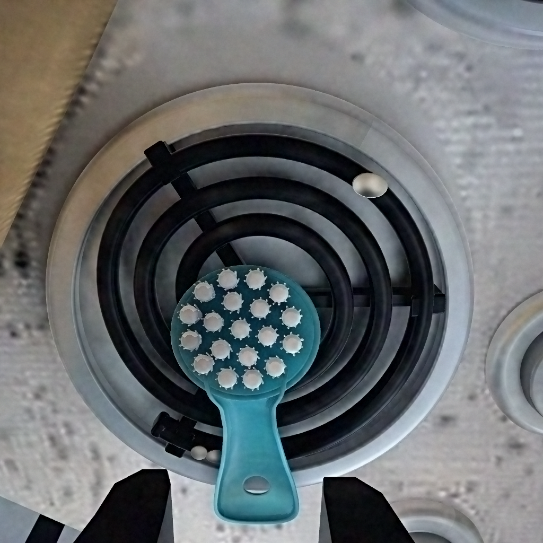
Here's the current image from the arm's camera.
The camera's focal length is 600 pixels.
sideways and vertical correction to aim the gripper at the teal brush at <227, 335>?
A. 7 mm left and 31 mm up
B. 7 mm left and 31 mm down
A. 7 mm left and 31 mm up
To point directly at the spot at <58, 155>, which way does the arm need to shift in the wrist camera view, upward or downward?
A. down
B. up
B. up
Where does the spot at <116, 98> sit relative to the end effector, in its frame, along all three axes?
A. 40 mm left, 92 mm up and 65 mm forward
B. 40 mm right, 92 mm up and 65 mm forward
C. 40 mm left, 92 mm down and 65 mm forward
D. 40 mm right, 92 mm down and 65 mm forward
A. 40 mm left, 92 mm up and 65 mm forward
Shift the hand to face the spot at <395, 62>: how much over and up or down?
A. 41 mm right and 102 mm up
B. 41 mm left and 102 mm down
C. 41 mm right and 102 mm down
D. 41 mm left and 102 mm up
A. 41 mm right and 102 mm up
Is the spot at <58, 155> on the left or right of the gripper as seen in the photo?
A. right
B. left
B. left
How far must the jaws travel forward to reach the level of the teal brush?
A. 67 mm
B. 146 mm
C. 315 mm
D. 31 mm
D. 31 mm
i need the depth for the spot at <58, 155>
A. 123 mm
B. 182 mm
B. 182 mm
